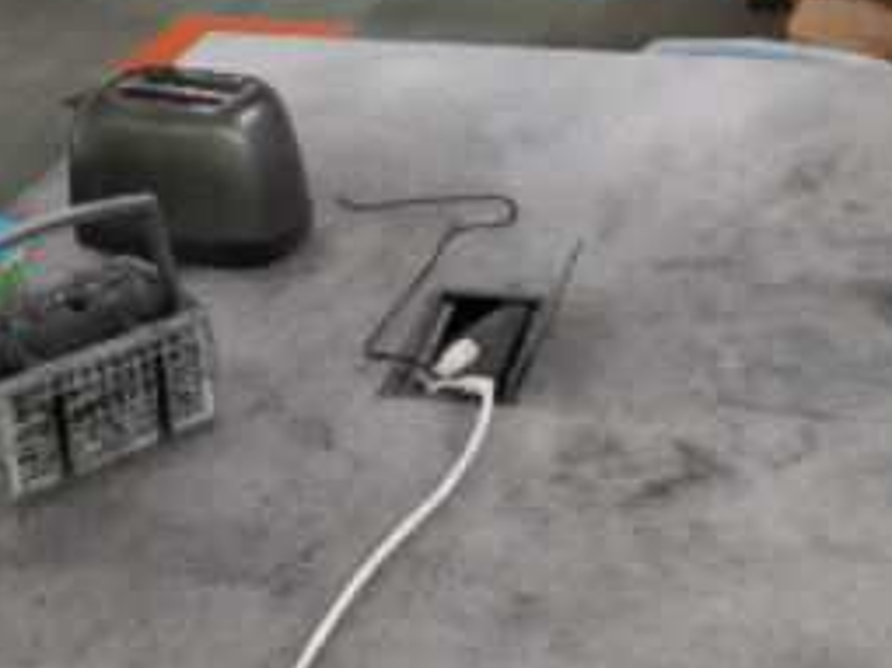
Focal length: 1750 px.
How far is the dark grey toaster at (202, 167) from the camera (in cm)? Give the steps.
True size ≈ 26.0 cm
Edges: (70, 167), (303, 167)
Size in the image = 303 − 70 = 233 px
Depth = focal length × true size / size in the image = 1750 × 26.0 / 233 = 195.3 cm
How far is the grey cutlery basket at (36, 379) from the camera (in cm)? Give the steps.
True size ≈ 22.8 cm
Edges: (11, 228), (110, 461)
Size in the image = √((110 − 11)² + (461 − 228)²) = 253 px
Depth = focal length × true size / size in the image = 1750 × 22.8 / 253 = 157.7 cm
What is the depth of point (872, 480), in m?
1.527
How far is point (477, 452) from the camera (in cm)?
157.9
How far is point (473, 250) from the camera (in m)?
1.966
